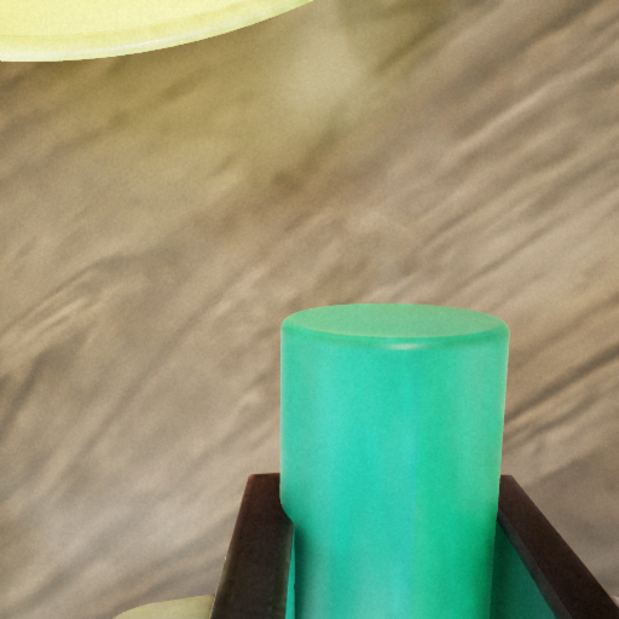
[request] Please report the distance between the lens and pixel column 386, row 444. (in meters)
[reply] 0.061 meters.
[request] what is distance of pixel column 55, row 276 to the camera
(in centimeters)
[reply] 13.7 centimeters.
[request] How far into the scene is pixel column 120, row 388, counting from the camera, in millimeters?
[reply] 141 millimeters.
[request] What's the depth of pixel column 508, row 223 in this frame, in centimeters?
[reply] 13.4 centimeters.
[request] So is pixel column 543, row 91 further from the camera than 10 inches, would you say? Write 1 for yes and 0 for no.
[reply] 0
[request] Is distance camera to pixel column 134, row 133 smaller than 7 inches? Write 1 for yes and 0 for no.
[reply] 1
